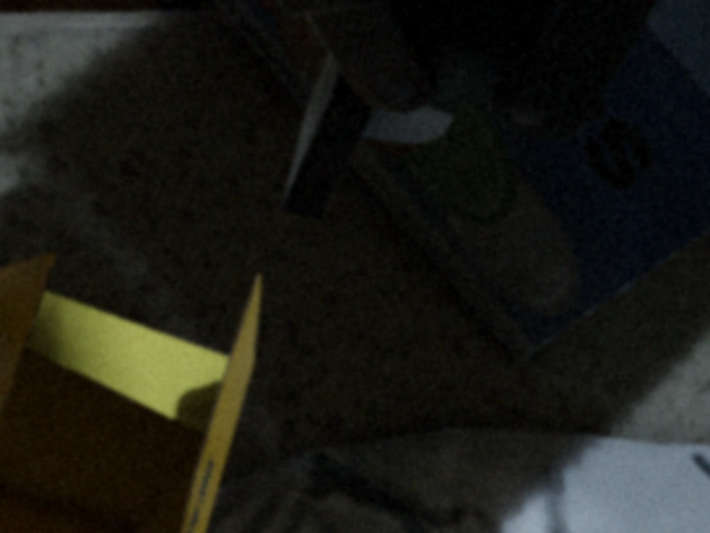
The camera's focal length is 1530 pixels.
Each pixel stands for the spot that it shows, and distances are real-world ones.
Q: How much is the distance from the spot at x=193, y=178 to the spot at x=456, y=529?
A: 17.9 cm.
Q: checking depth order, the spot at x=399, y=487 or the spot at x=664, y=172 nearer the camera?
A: The spot at x=664, y=172.
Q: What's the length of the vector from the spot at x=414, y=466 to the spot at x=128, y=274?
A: 13.3 cm.
